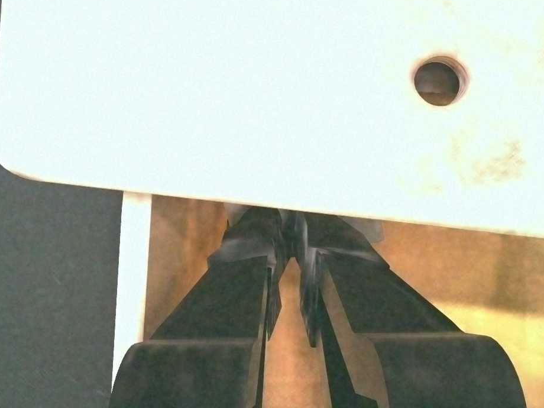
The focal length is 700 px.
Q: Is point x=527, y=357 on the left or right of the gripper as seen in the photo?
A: Right
